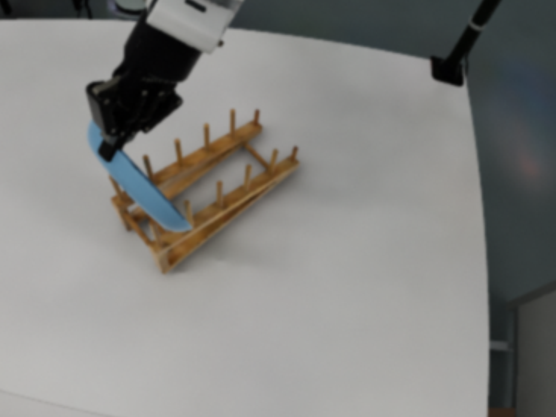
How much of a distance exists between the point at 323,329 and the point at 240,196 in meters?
0.25

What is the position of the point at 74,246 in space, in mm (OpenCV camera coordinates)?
(-343, 63, 761)

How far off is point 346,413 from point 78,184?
600mm

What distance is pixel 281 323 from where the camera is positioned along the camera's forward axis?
744 mm

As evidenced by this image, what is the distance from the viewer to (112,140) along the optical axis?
50.2cm

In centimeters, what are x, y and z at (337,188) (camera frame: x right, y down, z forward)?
(10.6, -3.5, 85.5)

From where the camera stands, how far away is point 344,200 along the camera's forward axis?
846 mm

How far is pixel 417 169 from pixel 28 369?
2.545ft

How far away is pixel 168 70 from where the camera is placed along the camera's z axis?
0.45 metres

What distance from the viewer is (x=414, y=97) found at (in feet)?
3.17

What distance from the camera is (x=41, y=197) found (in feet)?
2.59

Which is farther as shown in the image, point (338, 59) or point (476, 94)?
point (476, 94)

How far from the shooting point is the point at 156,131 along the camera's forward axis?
0.87 m

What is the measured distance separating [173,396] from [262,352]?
154 millimetres

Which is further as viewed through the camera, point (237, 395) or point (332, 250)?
point (332, 250)

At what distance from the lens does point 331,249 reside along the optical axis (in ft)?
2.64

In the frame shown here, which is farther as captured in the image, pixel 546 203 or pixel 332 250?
pixel 546 203
